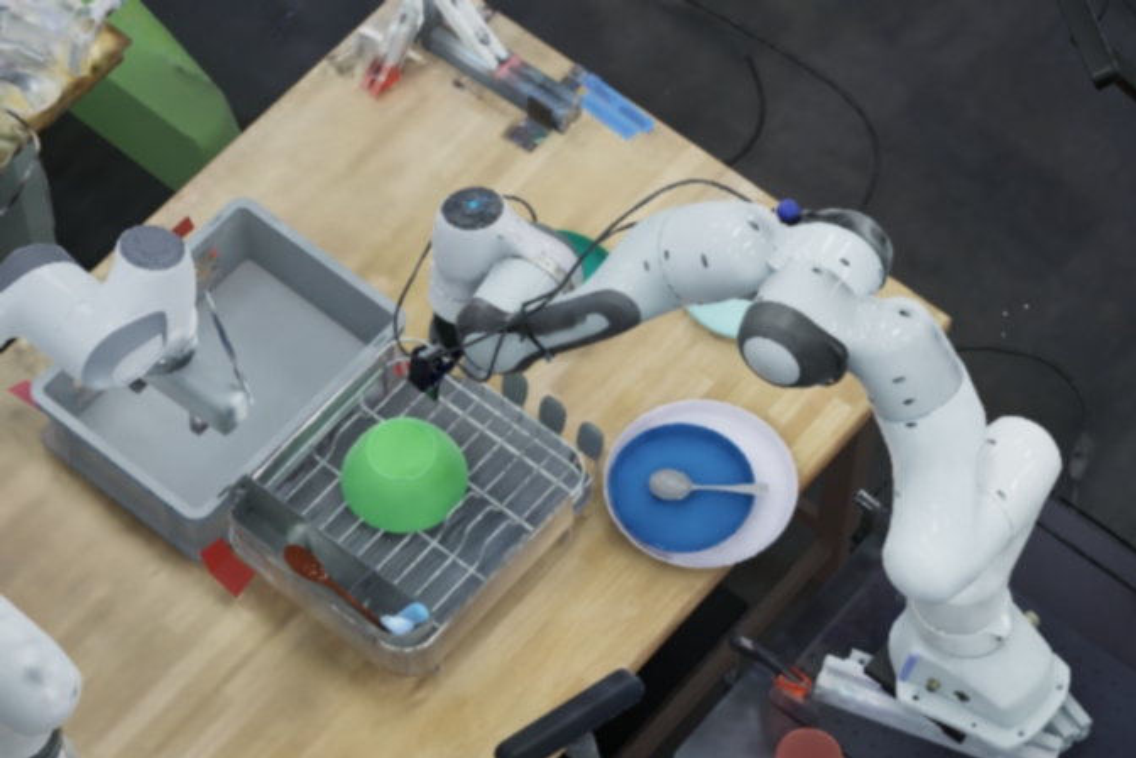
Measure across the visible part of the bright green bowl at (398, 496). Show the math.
True span ≈ 14.6 cm
Opposite edges: (362, 519), (446, 435)
Span in the image = √((446 − 362)² + (519 − 435)²) = 119 px
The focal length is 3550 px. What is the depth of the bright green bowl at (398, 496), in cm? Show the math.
Depth = focal length × true span ÷ span in the image = 3550 × 14.6 ÷ 119 = 435.5 cm
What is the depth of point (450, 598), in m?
4.339
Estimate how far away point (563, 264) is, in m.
4.059
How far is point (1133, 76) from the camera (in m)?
4.279
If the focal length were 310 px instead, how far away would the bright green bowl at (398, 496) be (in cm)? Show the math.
Depth = focal length × true span ÷ span in the image = 310 × 14.6 ÷ 119 = 38.0 cm
